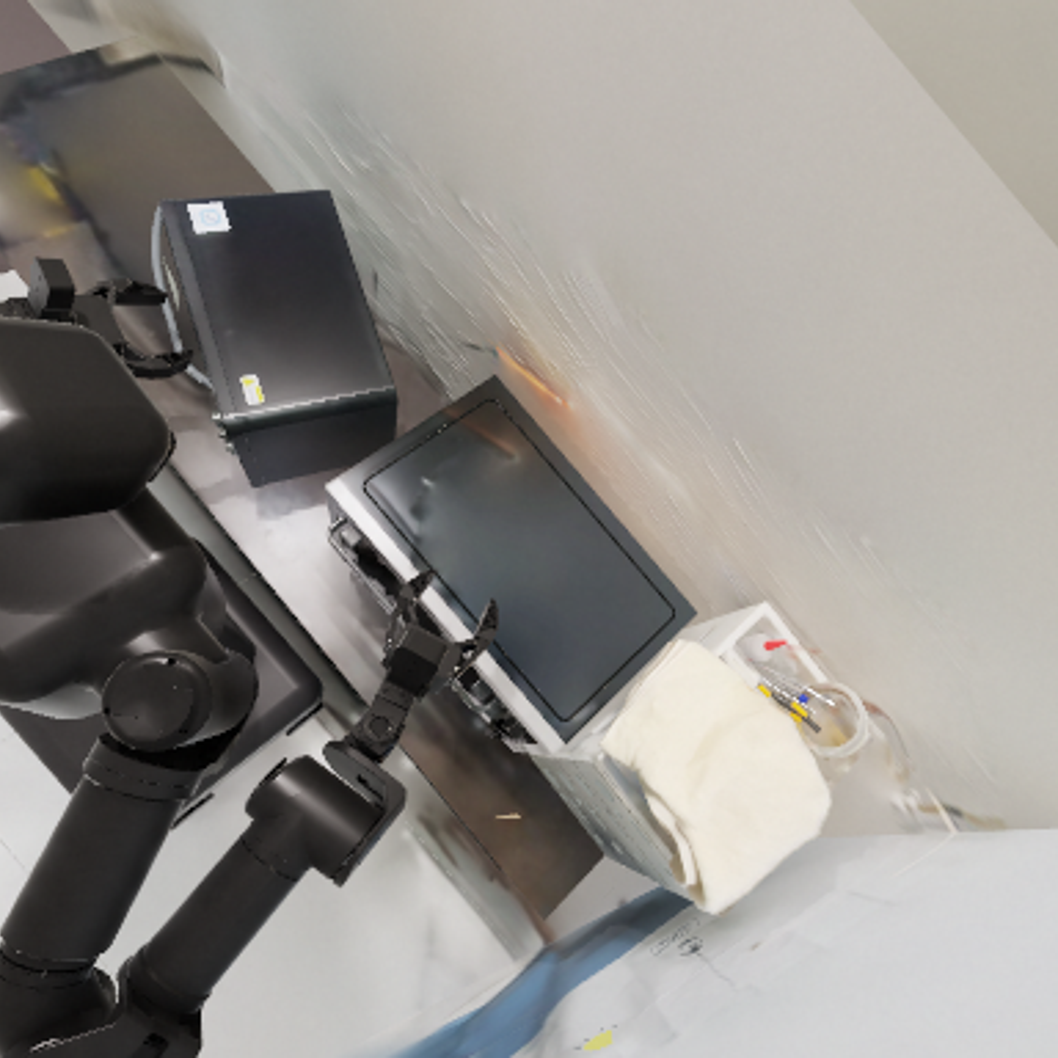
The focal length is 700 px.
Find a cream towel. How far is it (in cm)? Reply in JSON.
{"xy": [725, 761], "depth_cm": 90.0}
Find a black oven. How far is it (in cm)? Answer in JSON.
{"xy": [293, 246], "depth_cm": 117.5}
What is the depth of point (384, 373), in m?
1.17
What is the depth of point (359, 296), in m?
1.19
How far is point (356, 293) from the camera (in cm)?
119.0
